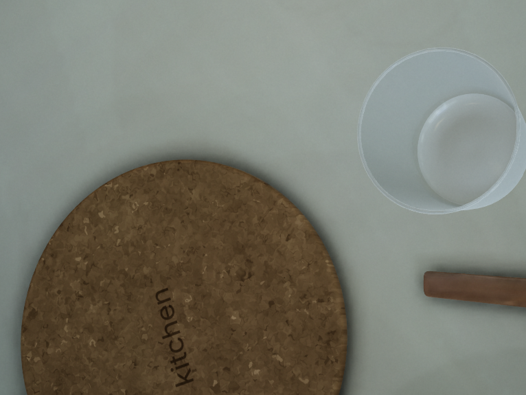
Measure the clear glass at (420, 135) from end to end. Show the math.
True span ≈ 7.8 cm
Edge pixels: (359, 151), (520, 111)
Span in the image = √((520 − 359)² + (151 − 111)²) = 166 px
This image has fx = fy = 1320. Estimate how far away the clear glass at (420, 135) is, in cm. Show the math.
Depth = focal length × true span / span in the image = 1320 × 7.8 / 166 = 62.0 cm
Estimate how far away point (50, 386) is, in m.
0.722
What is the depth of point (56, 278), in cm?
73.1
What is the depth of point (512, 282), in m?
0.646
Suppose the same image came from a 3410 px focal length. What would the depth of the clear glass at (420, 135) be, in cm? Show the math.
Depth = focal length × true span / span in the image = 3410 × 7.8 / 166 = 160.2 cm
